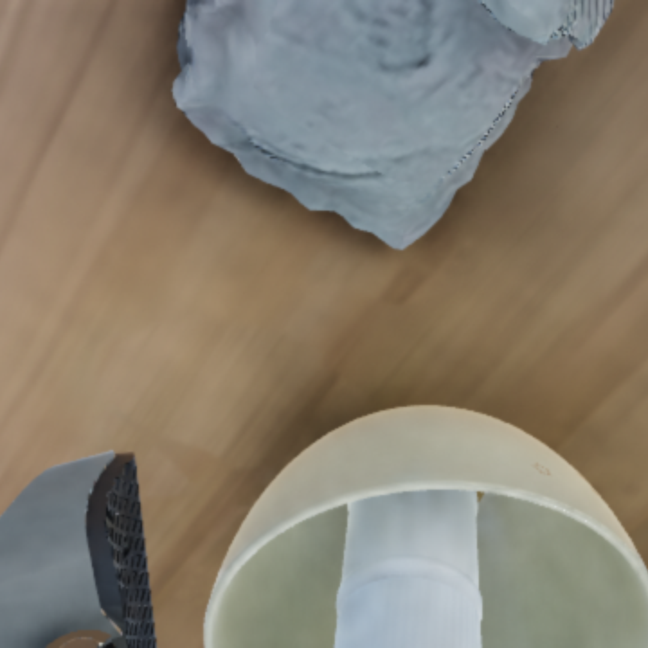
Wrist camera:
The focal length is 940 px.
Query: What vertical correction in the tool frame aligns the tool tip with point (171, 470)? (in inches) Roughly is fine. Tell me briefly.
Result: It's 2 inches down in the gripper's frame.
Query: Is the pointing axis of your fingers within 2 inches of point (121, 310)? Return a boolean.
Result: False
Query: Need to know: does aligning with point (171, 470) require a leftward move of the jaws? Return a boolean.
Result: True
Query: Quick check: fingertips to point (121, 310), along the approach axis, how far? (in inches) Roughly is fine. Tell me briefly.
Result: 4 inches along the approach axis.
